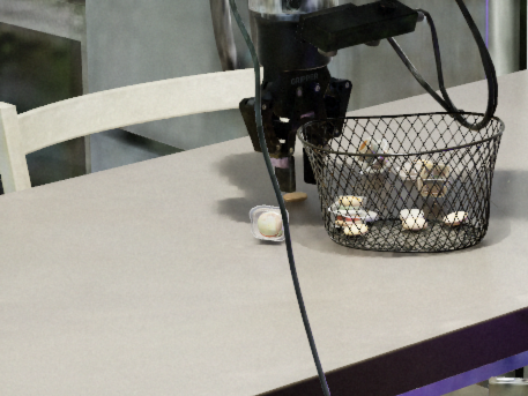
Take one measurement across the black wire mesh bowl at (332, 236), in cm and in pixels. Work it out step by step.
Physical size ≈ 17.3 cm
Edge pixels: (316, 182), (492, 182)
Size in pixels = 492 − 316 = 176 px
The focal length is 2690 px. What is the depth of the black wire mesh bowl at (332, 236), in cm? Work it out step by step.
Distance = focal length × physical size / size in pixels = 2690 × 17.3 / 176 = 264.4 cm
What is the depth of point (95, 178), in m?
2.796
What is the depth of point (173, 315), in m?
2.346
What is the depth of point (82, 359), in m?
2.235
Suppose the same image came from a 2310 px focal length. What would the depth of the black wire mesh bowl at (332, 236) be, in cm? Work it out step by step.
Distance = focal length × physical size / size in pixels = 2310 × 17.3 / 176 = 227.1 cm
